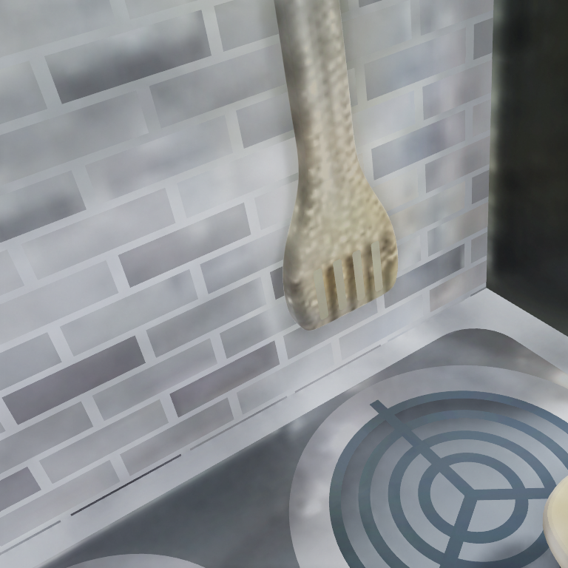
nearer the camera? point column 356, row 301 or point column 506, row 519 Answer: Point column 506, row 519
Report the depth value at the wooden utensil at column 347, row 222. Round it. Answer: Approximately 21 centimeters
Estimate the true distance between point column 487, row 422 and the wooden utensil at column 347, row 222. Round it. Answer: Approximately 9 centimeters
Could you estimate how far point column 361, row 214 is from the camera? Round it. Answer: Approximately 21 centimeters
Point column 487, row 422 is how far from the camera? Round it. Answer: Approximately 22 centimeters
